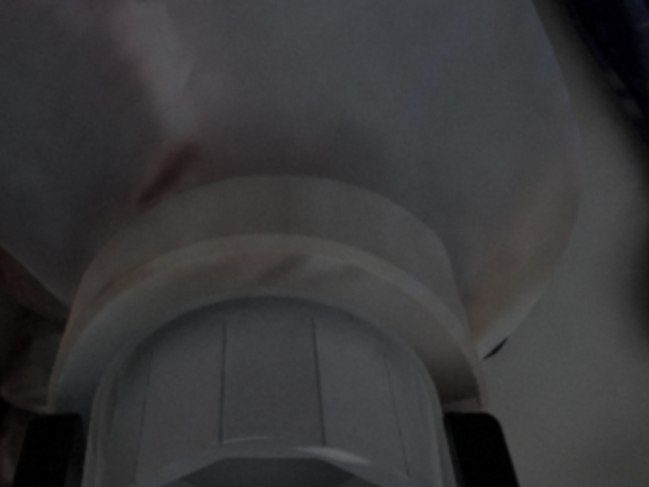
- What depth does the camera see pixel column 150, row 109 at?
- 0.136 m
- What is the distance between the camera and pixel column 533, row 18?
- 0.188 m
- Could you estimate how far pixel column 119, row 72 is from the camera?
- 0.135 m
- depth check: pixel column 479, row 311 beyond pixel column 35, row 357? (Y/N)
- N
